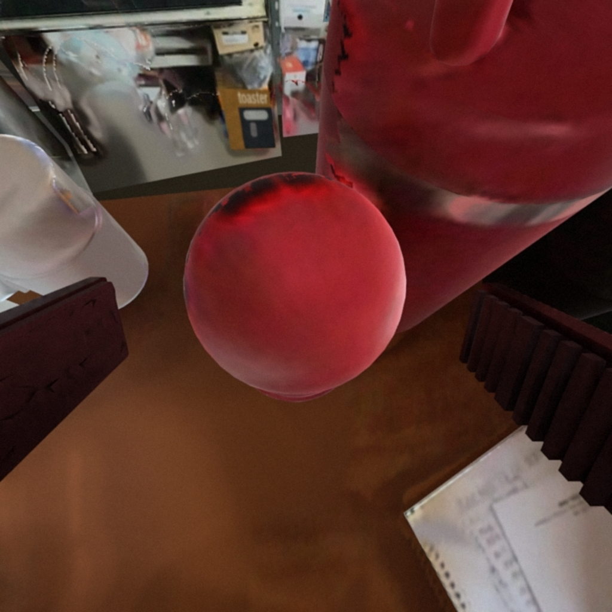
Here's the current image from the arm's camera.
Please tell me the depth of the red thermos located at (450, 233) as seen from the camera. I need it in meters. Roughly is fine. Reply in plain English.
Around 0.11m.
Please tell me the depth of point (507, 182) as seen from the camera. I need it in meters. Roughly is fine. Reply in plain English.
Around 0.09m.
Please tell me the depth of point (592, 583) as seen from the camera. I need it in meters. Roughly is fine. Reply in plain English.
Around 0.22m.
